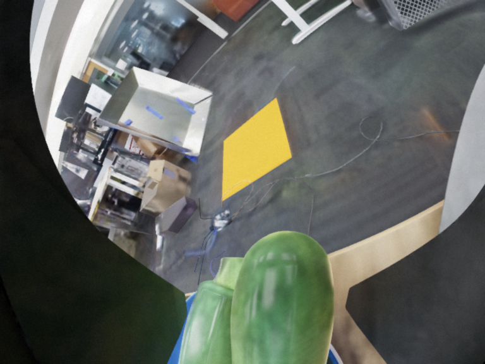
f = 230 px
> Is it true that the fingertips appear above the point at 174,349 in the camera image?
yes
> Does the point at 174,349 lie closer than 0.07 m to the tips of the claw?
no
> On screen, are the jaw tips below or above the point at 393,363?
above
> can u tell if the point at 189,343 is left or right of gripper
left
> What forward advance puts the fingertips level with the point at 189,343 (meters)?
0.008 m
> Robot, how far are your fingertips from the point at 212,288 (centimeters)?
3.6 cm
